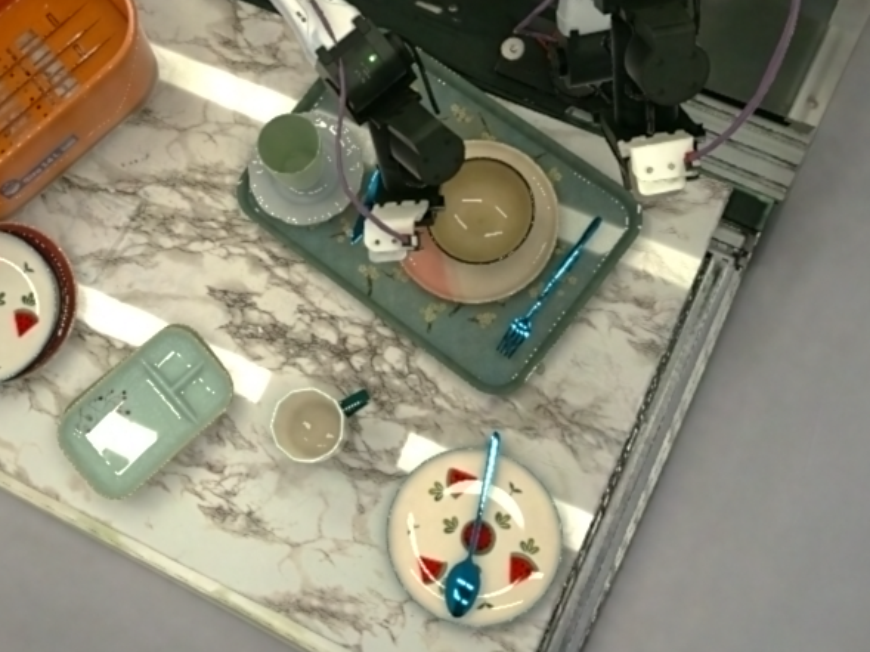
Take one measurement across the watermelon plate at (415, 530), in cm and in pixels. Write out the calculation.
True size ~ 20.6 cm
Opposite edges: (385, 538), (562, 538)
Size in the image = 562 - 385 = 177 px
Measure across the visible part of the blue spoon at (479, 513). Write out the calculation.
True size ~ 21.7 cm
Opposite edges: (454, 617), (499, 436)
Size in the image = sqrt((499 - 454)**2 + (617 - 436)**2) = 187 px
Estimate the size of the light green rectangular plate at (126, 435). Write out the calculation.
True size ~ 21.6 cm
Opposite edges: (78, 471), (209, 353)
Size in the image = sqrt((209 - 78)**2 + (471 - 353)**2) = 176 px
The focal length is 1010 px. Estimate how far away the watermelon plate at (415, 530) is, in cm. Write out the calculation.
Distance = focal length * true size / size in the image = 1010 * 20.6 / 177 = 117.5 cm
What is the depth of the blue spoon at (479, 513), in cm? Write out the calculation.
Distance = focal length * true size / size in the image = 1010 * 21.7 / 187 = 117.2 cm
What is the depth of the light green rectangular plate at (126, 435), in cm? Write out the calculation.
Distance = focal length * true size / size in the image = 1010 * 21.6 / 176 = 124.0 cm
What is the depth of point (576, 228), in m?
1.25
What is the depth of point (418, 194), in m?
1.10
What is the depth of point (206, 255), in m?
1.32
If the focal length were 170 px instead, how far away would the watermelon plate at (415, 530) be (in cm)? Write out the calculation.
Distance = focal length * true size / size in the image = 170 * 20.6 / 177 = 19.8 cm
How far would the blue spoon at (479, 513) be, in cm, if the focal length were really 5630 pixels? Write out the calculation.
Distance = focal length * true size / size in the image = 5630 * 21.7 / 187 = 653.3 cm
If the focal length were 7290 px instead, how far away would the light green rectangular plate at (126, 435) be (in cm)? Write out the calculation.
Distance = focal length * true size / size in the image = 7290 * 21.6 / 176 = 894.7 cm
